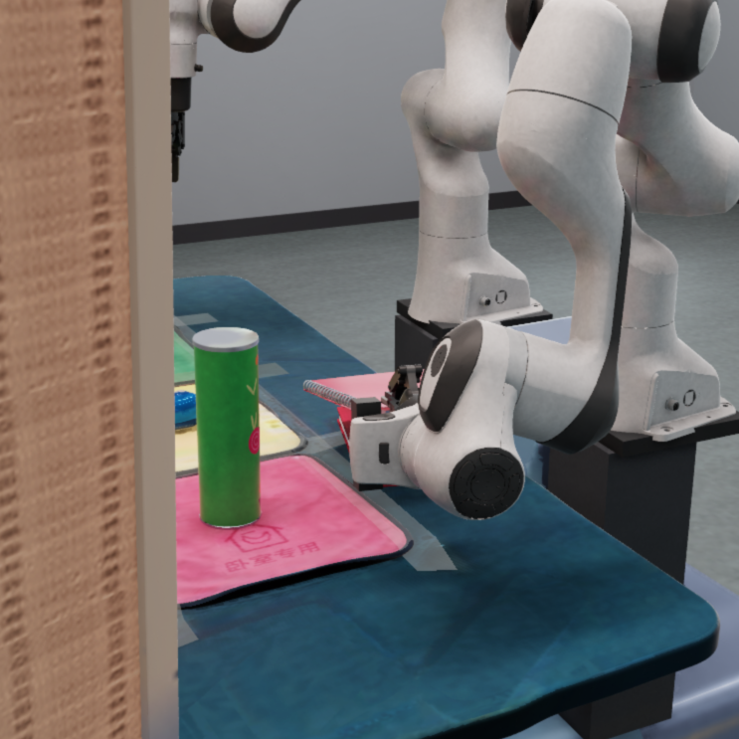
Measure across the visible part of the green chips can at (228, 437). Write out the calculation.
Real size ≈ 6.5 cm
Edges: (197, 438), (259, 437)
Size in pixels = √((259 − 197)² + (438 − 437)²) = 62 px
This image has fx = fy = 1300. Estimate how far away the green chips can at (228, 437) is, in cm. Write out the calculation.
Distance = focal length × real size / size in pixels = 1300 × 6.5 / 62 = 136.3 cm
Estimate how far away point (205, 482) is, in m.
1.392
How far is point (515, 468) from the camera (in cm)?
116.1
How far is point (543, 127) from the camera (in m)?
1.181
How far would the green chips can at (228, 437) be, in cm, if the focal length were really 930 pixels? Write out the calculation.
Distance = focal length × real size / size in pixels = 930 × 6.5 / 62 = 97.5 cm
